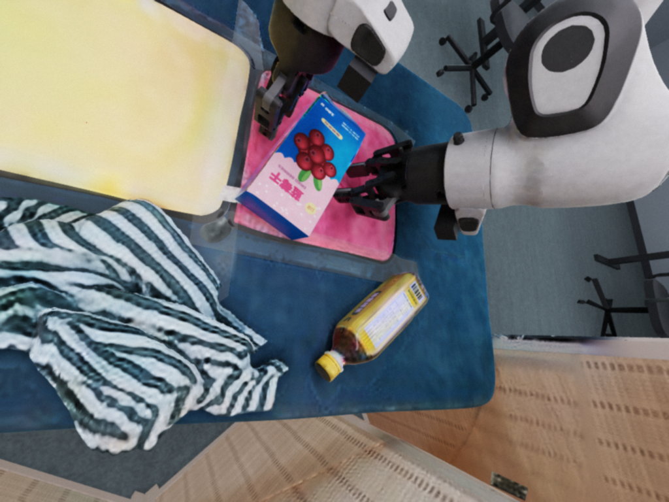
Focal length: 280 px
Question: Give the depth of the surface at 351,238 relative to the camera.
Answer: 466 millimeters

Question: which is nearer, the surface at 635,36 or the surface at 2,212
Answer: The surface at 635,36

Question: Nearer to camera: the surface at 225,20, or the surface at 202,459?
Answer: The surface at 225,20

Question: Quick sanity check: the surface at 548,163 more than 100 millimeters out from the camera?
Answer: Yes

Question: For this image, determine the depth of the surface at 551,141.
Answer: 250 millimeters

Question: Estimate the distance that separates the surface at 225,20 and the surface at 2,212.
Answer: 392 millimeters

